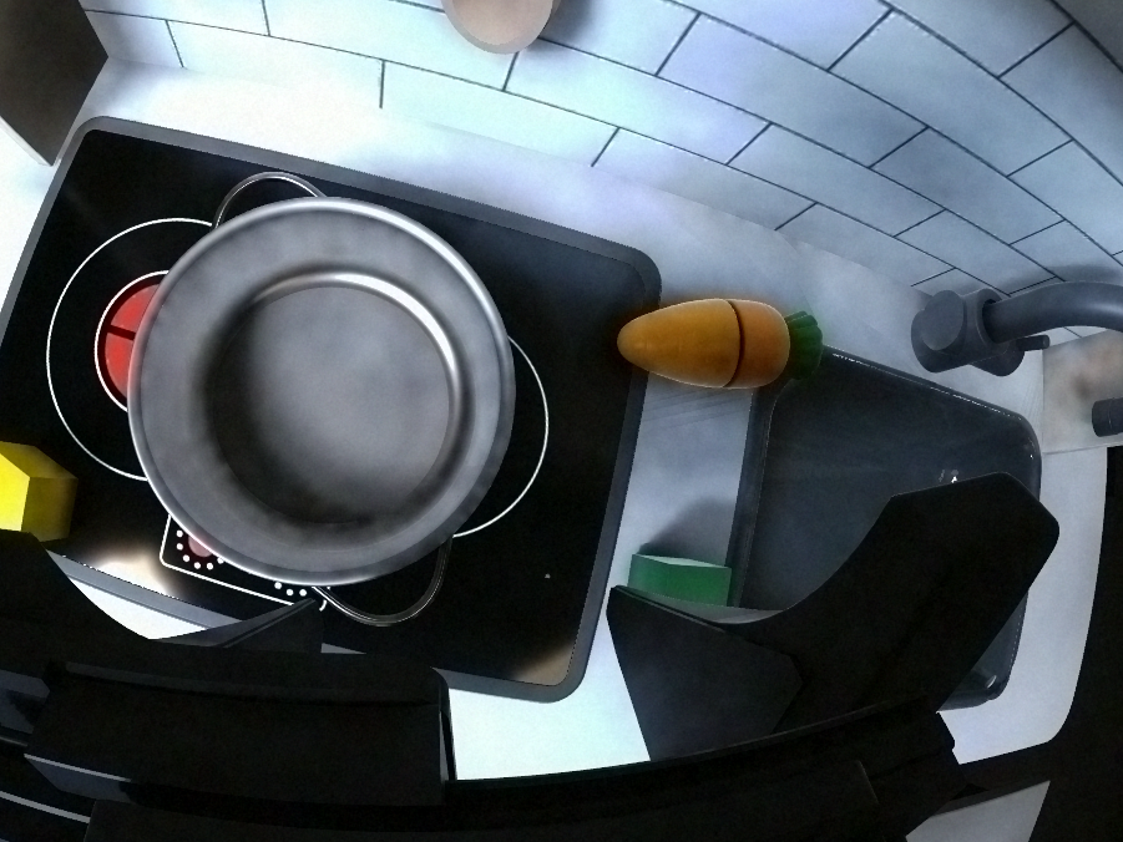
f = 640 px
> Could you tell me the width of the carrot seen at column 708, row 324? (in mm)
31 millimeters
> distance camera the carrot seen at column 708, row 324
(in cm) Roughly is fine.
23 centimeters
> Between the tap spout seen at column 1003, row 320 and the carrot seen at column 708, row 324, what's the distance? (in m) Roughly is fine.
0.16 meters
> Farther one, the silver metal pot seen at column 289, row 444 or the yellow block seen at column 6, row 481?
The silver metal pot
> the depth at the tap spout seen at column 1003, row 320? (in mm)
230 millimeters
